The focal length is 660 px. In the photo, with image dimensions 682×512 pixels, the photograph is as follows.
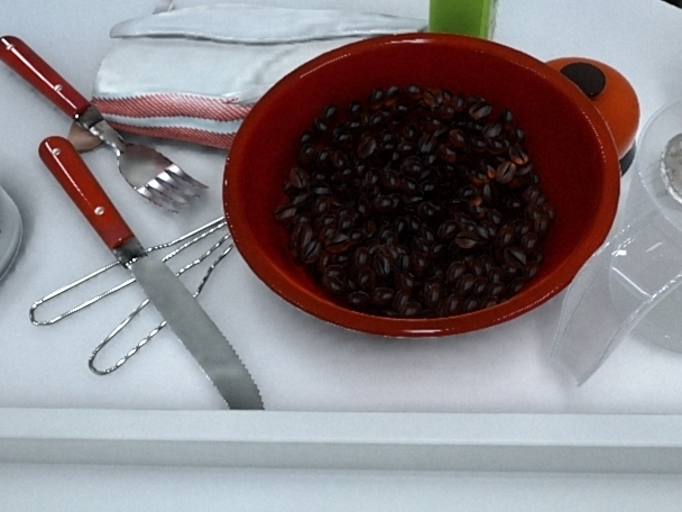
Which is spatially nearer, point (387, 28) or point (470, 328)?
point (470, 328)

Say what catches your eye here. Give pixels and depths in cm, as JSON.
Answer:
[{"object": "red handled knife", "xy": [205, 334], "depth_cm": 29.6}]

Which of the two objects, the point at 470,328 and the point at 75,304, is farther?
the point at 75,304

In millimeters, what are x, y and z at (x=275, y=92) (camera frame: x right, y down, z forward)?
(-29, -73, 305)

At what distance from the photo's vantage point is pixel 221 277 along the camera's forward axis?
0.319 metres

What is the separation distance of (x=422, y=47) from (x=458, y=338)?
0.456 ft

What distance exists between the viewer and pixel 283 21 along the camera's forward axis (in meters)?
0.381

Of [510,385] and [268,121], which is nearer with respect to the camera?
[510,385]

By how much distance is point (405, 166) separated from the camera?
30.8 cm

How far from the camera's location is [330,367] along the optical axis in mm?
286

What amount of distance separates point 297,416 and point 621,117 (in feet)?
0.662

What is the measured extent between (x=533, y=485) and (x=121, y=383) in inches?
7.05

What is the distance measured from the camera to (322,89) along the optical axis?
1.042 ft

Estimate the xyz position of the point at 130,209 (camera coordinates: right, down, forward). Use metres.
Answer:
(-0.107, -0.023, 0.349)

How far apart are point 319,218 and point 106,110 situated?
13.8 cm

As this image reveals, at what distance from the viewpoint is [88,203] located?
13.34 inches

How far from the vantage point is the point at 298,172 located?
0.999 ft

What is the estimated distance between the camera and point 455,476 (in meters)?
0.248
